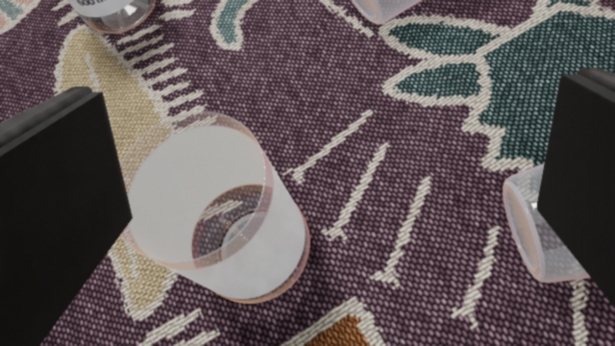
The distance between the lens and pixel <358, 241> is 24.7 centimeters.
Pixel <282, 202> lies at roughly 19.0 centimeters from the camera.
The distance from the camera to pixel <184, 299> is 25.0 centimeters.
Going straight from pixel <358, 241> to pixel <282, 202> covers 7.2 centimeters.
